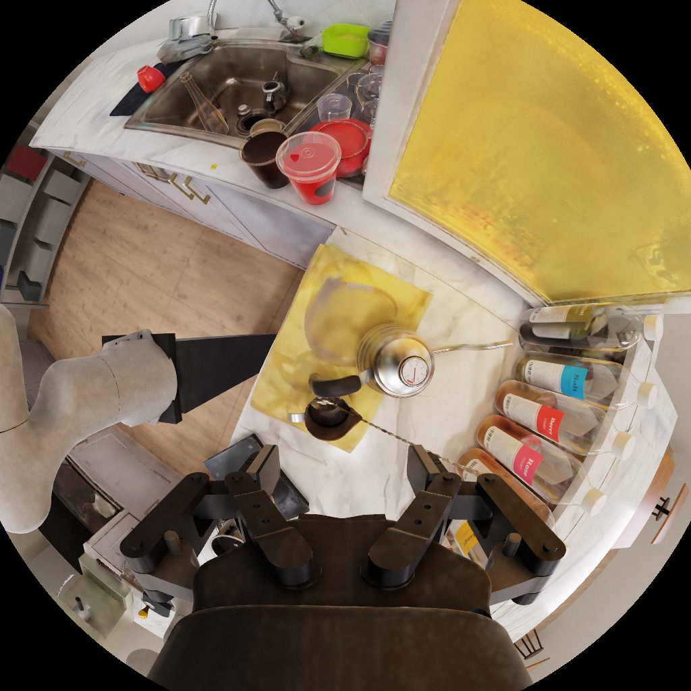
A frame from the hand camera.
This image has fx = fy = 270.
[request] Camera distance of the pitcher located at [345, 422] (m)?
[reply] 0.428 m
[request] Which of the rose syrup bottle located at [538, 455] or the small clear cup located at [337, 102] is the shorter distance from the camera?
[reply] the rose syrup bottle
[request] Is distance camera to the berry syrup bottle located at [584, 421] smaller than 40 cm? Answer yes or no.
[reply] yes
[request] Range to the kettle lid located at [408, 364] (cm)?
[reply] 28.9 cm
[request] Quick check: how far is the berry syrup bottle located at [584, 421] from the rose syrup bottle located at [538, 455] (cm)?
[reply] 8.2 cm
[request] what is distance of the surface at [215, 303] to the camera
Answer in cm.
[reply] 124.2 cm
